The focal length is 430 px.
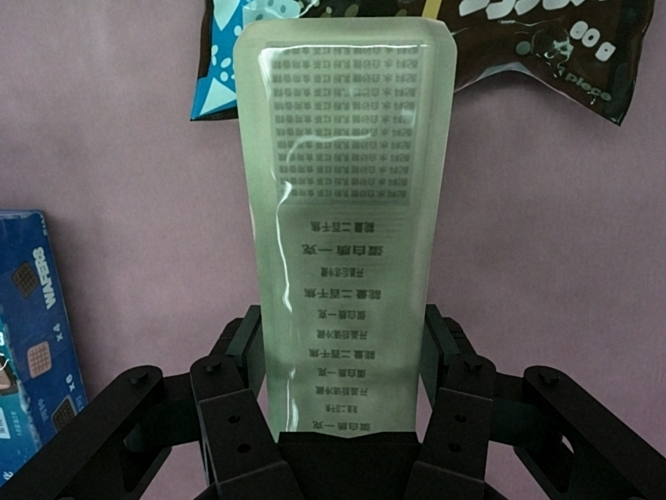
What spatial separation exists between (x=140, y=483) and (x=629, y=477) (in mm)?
108

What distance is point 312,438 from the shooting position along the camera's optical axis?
96 millimetres

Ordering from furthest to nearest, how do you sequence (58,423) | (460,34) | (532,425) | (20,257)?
(58,423) > (20,257) > (460,34) > (532,425)

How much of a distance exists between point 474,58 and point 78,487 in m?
0.194

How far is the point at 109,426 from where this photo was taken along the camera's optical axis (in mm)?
97

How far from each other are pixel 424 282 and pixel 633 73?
0.440 feet

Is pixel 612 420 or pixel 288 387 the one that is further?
pixel 288 387

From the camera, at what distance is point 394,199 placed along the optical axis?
10.8 centimetres

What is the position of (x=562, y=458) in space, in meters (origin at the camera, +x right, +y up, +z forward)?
(0.060, -0.055, 0.113)

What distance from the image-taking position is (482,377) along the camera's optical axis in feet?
0.375

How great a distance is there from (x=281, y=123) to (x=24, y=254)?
208 mm

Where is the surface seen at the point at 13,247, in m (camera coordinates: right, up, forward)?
(-0.169, 0.002, 0.227)

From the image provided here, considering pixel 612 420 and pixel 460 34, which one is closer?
pixel 612 420

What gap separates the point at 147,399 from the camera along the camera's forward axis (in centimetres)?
10.8

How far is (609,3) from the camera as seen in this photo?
0.591 ft

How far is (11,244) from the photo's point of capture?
0.741ft

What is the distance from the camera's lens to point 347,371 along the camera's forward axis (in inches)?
5.03

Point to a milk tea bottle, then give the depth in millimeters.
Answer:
(329, 218), 111 millimeters
